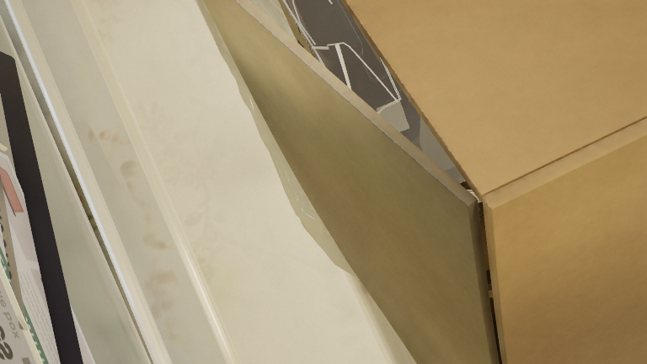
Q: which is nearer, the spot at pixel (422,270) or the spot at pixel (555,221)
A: the spot at pixel (555,221)
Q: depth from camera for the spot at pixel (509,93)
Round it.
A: 12 cm
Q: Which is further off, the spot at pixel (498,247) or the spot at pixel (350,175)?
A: the spot at pixel (350,175)
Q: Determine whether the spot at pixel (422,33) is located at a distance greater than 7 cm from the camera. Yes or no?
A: yes
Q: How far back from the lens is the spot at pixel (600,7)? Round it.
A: 13 cm
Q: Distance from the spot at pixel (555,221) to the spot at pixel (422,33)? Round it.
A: 4 cm
